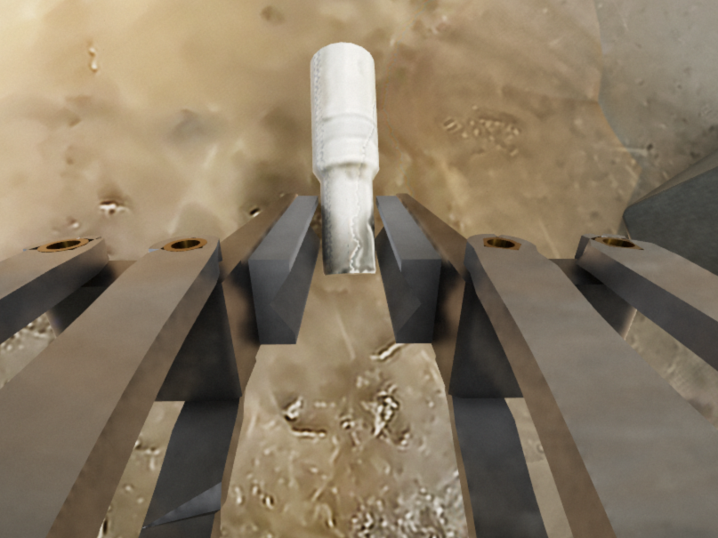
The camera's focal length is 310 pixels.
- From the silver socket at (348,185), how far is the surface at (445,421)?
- 11.2 centimetres
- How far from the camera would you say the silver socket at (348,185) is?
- 9.9 centimetres
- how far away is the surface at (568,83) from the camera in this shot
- 15.6 centimetres
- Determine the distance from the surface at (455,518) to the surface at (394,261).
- 12.4 centimetres
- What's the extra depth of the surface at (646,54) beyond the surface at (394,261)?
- 6.8 centimetres
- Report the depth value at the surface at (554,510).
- 13.8 centimetres
